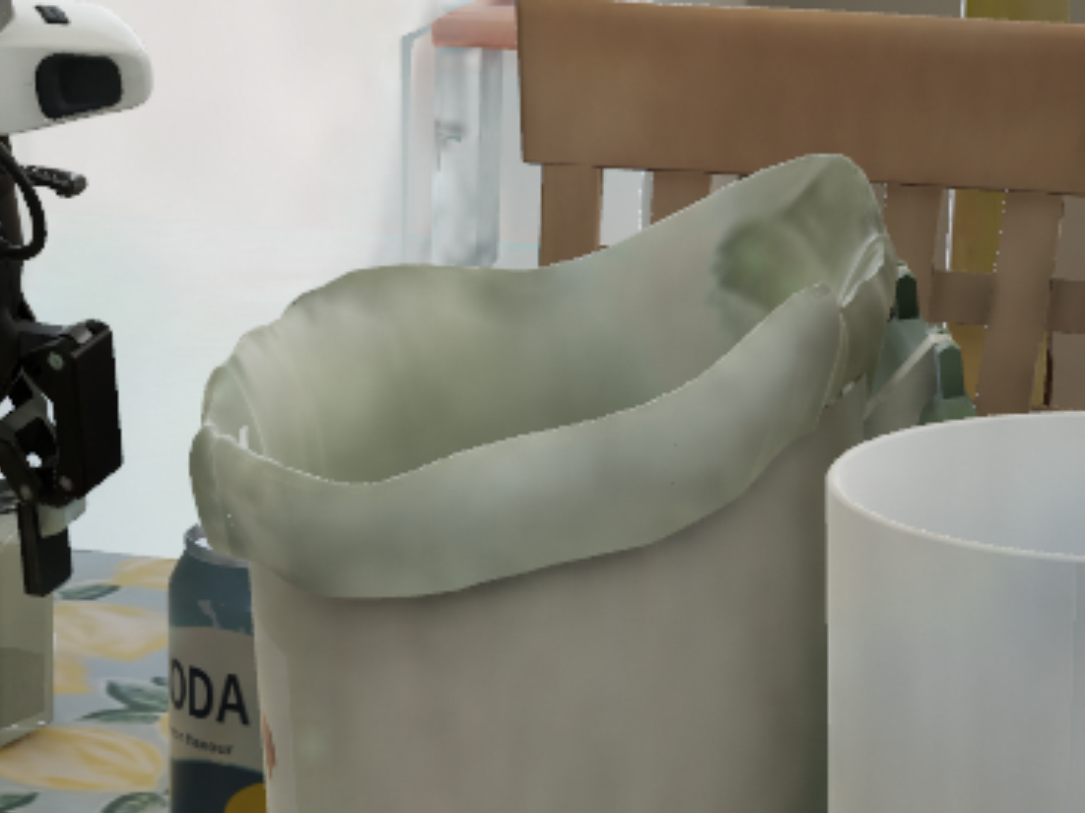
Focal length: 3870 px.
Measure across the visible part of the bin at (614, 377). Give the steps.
Actual span ≈ 18.8 cm
Edge pixels: (192, 484), (889, 309)
Span in pixels = √((889 − 192)² + (484 − 309)²) = 719 px
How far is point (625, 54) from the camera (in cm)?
199.6
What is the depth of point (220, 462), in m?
1.009
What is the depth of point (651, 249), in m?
1.189
